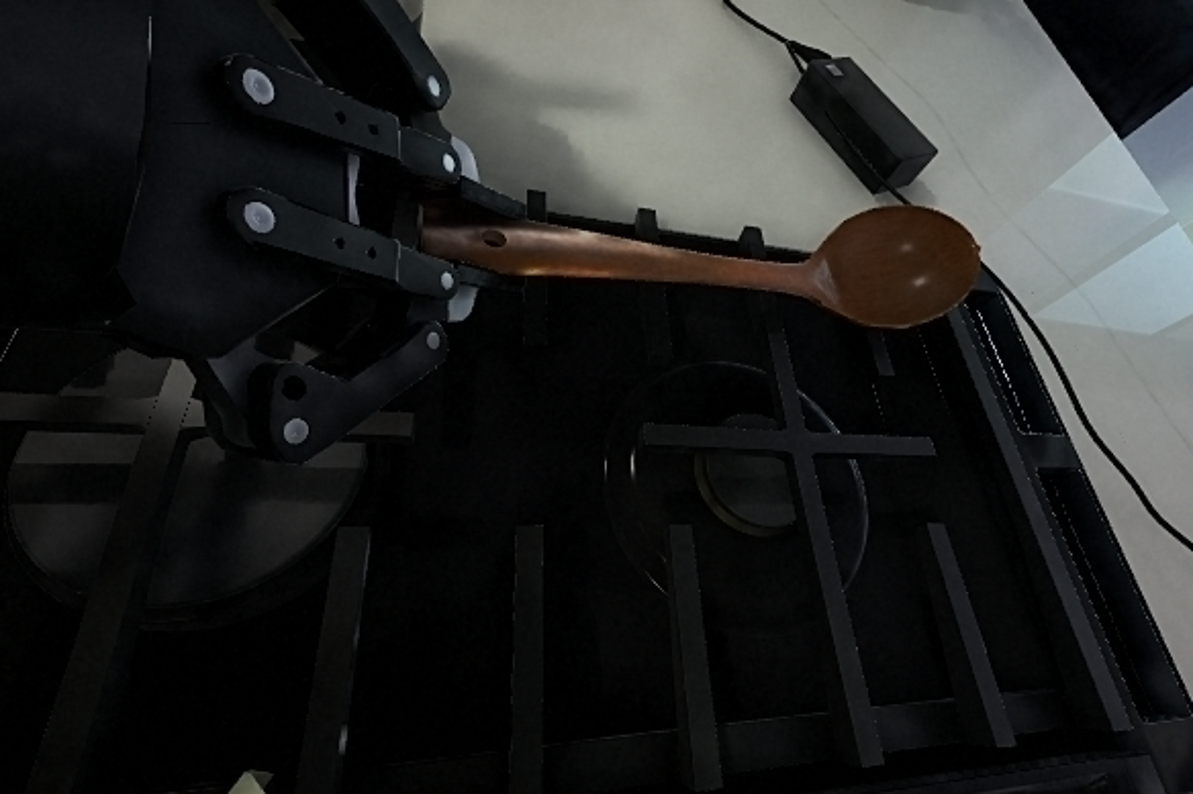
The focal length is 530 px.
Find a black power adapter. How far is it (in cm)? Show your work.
Location: (846, 98)
Endpoints: (806, 68), (913, 180)
Size in the image = sqrt((913 - 806)**2 + (180 - 68)**2) = 155 px
Physical size ~ 11.7 cm
Distance = focal length * physical size / size in the image = 530 * 11.7 / 155 = 40.0 cm
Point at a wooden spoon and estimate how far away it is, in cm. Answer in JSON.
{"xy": [897, 243], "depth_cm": 28.1}
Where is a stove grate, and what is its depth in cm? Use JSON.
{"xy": [693, 750], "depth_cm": 17.4}
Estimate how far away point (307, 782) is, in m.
0.146
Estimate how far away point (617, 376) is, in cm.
29.2
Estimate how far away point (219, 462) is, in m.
0.201
